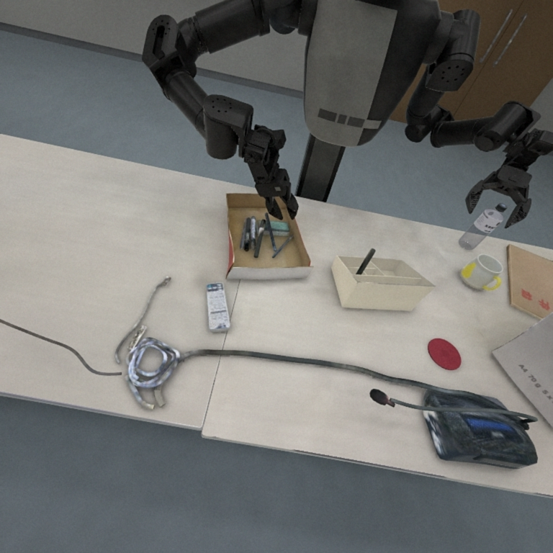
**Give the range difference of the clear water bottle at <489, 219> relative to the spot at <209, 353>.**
By about 31.9 cm.

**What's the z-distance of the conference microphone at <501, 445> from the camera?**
I'd say 57.3 cm.

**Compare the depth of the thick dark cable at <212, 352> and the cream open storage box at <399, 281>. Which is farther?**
The cream open storage box, it's more distant.

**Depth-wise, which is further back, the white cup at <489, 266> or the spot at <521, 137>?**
The farther one is the white cup at <489, 266>.

